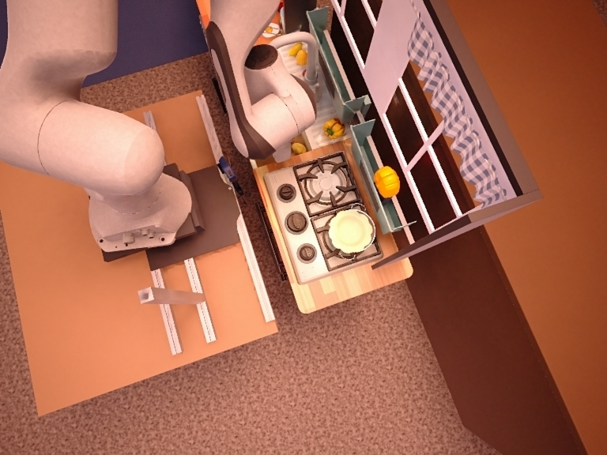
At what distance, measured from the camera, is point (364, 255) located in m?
0.90

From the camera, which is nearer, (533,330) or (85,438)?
(533,330)

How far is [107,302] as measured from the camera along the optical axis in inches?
34.54

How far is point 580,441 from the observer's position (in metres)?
0.67

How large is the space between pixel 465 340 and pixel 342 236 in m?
0.54

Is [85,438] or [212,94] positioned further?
[212,94]

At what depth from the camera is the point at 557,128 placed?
79.7cm

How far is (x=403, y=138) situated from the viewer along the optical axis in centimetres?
102.5

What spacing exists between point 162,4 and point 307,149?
2.694ft

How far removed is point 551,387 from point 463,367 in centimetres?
45.6

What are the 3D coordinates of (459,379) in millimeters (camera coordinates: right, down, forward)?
(511, 498, 1211)

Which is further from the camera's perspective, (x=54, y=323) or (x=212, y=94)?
(x=212, y=94)

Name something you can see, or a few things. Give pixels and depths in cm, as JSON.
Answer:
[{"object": "pale yellow scalloped plate", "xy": [349, 227], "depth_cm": 83.4}, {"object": "black bar", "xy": [271, 242], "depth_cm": 97.1}, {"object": "tap spout", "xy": [309, 74], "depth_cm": 90.6}]

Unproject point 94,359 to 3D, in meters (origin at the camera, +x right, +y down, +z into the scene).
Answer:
(-0.481, 0.304, 0.850)

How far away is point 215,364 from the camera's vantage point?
136.0cm

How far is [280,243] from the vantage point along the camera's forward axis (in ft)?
3.00

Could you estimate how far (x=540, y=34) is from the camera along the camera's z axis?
84.5cm

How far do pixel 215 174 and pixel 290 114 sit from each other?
1.011 feet
